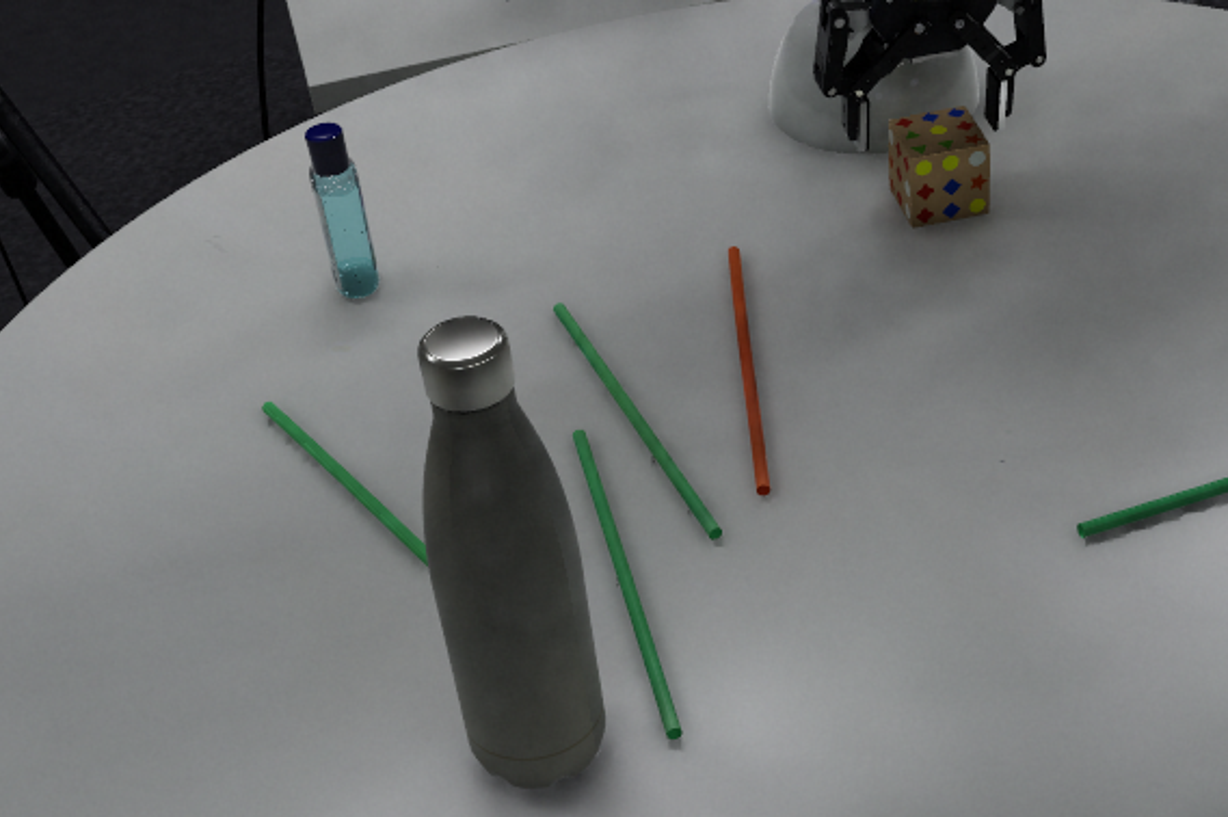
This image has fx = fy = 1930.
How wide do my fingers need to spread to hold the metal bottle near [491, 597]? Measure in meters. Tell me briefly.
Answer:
The metal bottle near [491, 597]: about 0.07 meters.
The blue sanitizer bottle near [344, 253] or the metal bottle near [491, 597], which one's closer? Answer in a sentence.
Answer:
I'd say the metal bottle.
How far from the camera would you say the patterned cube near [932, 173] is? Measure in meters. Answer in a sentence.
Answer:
That's 1.26 meters.
